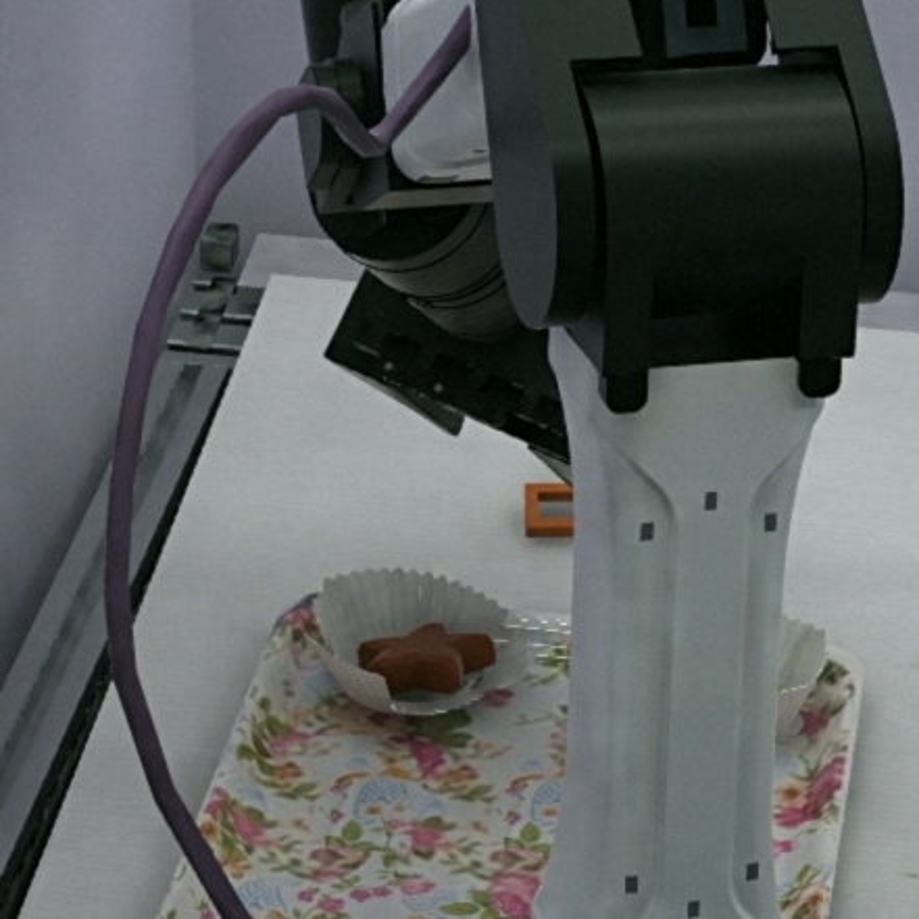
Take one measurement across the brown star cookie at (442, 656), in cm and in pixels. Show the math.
Physical size ≈ 5.0 cm
Opposite edges: (358, 660), (495, 655)
Apparent size = √((495 − 358)² + (660 − 655)²) = 137 px
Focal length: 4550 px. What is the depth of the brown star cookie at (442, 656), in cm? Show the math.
Distance = focal length × physical size / apparent size = 4550 × 5.0 / 137 = 166.1 cm
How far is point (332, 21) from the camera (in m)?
1.446
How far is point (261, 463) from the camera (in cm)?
180.1
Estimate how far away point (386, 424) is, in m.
1.840
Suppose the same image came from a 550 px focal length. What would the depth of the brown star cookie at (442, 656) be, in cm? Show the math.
Distance = focal length × physical size / apparent size = 550 × 5.0 / 137 = 20.1 cm
